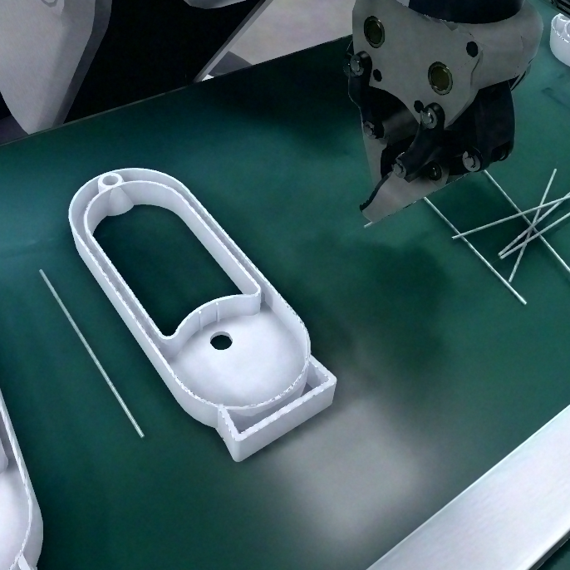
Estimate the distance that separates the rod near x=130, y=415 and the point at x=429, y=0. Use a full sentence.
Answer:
The real-world distance between the rod near x=130, y=415 and the point at x=429, y=0 is approximately 20.2 cm.
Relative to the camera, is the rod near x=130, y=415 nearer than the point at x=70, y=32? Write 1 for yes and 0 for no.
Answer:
1
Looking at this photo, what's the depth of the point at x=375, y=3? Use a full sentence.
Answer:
The point at x=375, y=3 sits 27.2 cm from the camera.
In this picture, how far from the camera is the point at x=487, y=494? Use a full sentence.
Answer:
The distance between the lens and the point at x=487, y=494 is 28.1 cm.
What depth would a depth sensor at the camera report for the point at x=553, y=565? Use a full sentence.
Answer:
The point at x=553, y=565 lies at roughly 27.5 cm from the camera.
